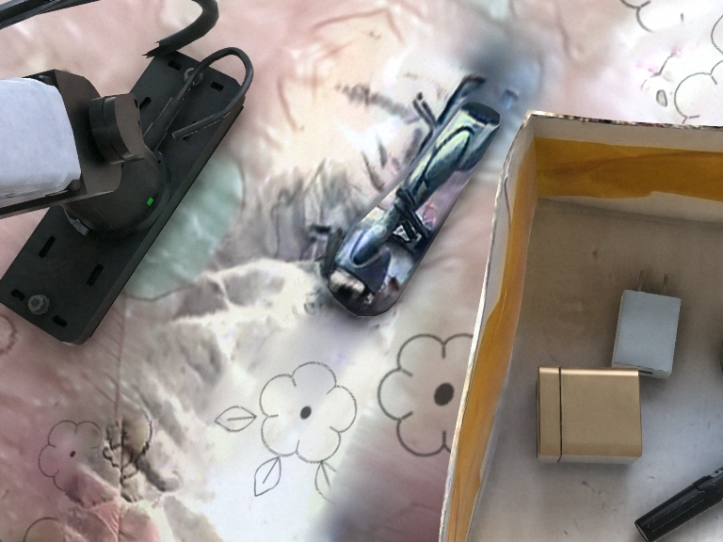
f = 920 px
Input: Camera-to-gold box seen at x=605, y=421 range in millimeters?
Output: Somewhere near 466 millimetres.
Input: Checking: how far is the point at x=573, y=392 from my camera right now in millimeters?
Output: Close to 473 millimetres.
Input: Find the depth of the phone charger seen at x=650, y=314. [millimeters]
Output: It's 504 millimetres away.
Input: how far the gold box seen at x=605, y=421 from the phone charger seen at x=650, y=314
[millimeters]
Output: Around 73 millimetres, point to point.
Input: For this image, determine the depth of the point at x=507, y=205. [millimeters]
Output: Depth: 441 millimetres.
